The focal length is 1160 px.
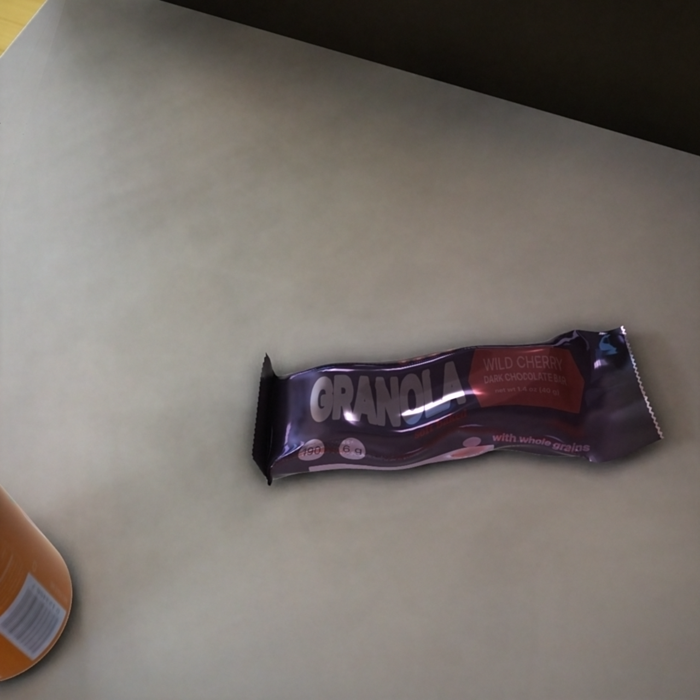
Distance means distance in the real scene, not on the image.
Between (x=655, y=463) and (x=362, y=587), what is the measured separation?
0.381 feet

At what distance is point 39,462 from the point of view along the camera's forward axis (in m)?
0.45

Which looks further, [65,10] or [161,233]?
[65,10]

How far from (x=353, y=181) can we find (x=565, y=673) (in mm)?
228

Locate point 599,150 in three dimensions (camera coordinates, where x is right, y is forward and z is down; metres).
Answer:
(0.108, 0.504, -0.086)

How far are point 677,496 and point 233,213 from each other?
22.0cm

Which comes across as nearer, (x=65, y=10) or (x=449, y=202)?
(x=449, y=202)

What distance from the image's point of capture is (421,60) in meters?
0.53

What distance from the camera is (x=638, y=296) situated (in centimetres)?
46.4

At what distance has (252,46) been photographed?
556mm

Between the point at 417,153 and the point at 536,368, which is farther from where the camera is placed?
the point at 417,153

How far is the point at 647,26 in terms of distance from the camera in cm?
45.1

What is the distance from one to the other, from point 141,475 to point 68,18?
259 mm

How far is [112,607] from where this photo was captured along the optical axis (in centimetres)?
41.9

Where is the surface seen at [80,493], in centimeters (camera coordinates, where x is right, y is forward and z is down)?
(-10.2, 44.3, 5.5)

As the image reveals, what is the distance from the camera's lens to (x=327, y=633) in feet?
1.33

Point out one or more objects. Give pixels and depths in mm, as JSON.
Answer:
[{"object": "purple snack bar", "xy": [579, 408], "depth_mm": 425}]

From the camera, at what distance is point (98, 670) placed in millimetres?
407
